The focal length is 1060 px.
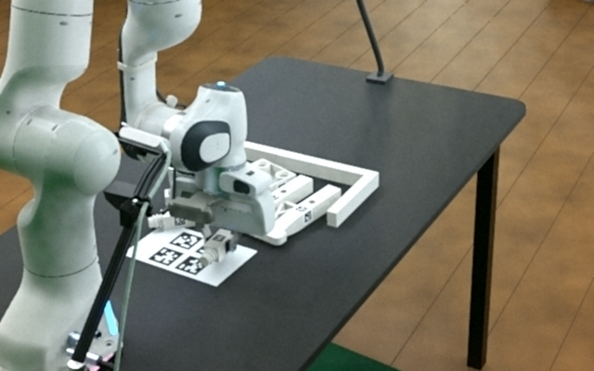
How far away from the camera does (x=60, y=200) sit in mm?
1491

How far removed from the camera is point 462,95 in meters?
2.483

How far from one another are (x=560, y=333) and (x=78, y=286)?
1.671 meters

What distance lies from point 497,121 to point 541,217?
1.127 meters

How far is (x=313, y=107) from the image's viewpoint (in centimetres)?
245.9

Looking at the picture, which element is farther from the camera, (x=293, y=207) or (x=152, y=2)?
(x=293, y=207)

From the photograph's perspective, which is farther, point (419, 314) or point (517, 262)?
point (517, 262)

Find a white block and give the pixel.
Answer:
(223,236)

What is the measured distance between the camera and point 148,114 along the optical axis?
1.745m

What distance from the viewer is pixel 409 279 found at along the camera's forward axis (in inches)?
123.01

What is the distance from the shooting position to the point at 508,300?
3012mm

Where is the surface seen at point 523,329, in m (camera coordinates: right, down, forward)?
(0.619, 0.394, 2.894)

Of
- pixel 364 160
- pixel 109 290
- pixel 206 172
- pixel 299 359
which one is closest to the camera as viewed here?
pixel 109 290

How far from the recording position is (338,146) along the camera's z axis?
2.280m

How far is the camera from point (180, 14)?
5.213 ft

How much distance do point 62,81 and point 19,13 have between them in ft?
0.356

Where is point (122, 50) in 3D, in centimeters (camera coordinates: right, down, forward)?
(-27.7, -21.5, 169.0)

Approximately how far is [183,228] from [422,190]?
0.479 meters
